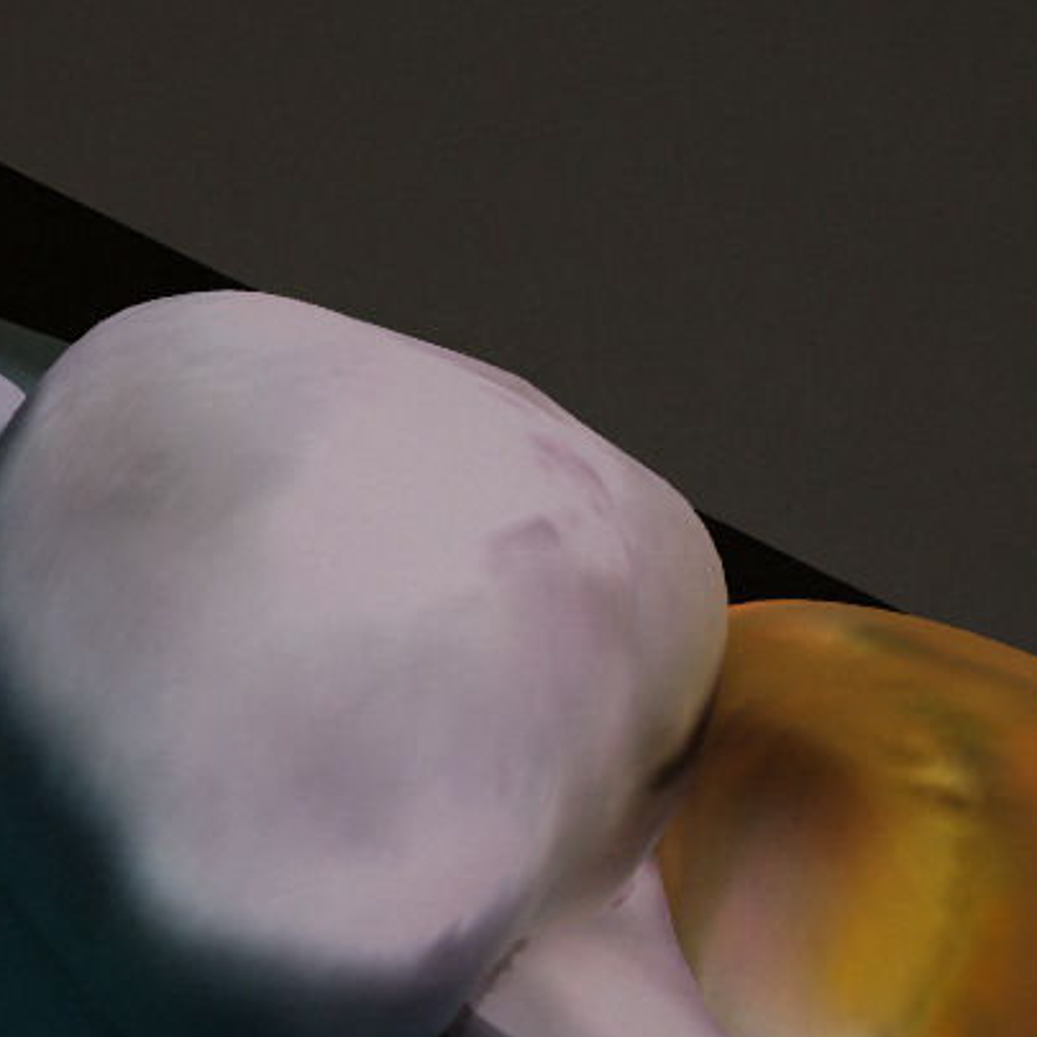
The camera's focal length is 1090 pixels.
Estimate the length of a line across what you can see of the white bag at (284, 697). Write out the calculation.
True span ≈ 14.8 cm
Opposite edges: (77, 982), (518, 376)
Span in pixels = √((518 - 77)² + (982 - 376)²) = 749 px
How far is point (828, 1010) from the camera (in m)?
0.255
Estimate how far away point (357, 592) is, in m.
0.179
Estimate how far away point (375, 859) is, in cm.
16.7
